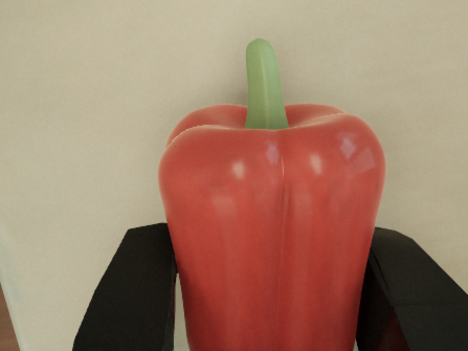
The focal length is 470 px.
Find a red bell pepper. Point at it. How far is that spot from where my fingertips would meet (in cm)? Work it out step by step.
Where the fingertips would meet: pixel (261, 230), depth ≈ 11.3 cm
Red bell pepper: pixel (252, 242), depth ≈ 8.3 cm
Forward = object depth − fingertip depth = 8.3 − 11.3 = -3.0 cm
Right of the fingertips ≈ -0.5 cm
Down from the fingertips ≈ -0.3 cm
Straight-line distance = √(forward² + right² + down²) = √((-3.0)² + (-0.5)² + (-0.3)²) = 3.1 cm
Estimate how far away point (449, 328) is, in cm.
7.9
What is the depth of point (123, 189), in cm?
13.6
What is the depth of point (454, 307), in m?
0.084
